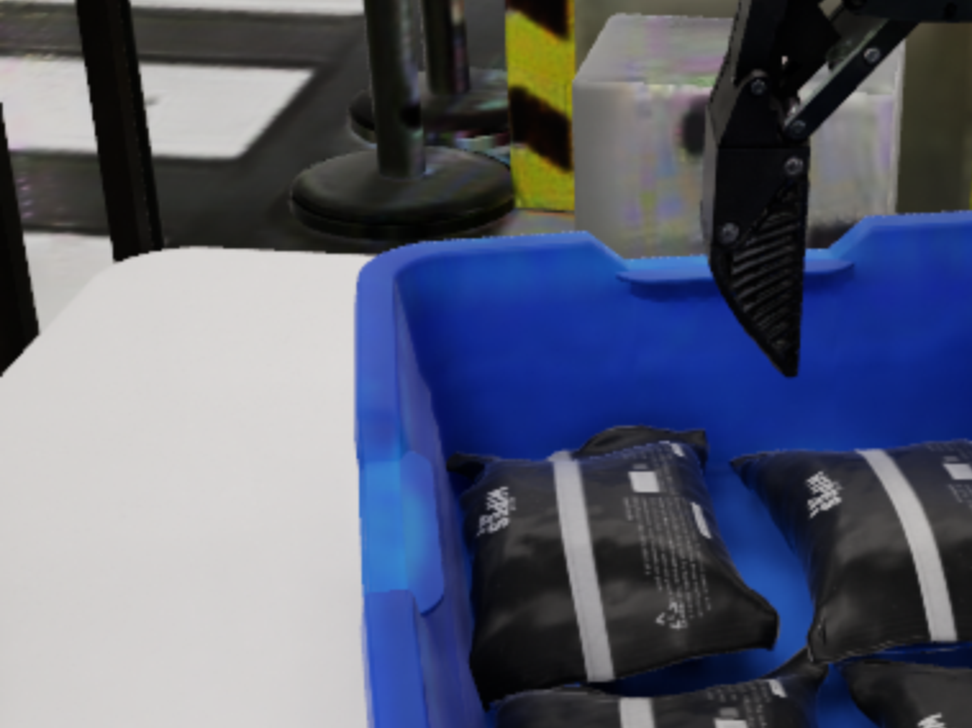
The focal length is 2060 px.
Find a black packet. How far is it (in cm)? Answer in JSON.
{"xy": [562, 539], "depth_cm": 56.6}
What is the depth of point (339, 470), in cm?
67.9
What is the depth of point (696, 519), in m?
0.579
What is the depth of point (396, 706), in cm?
42.6
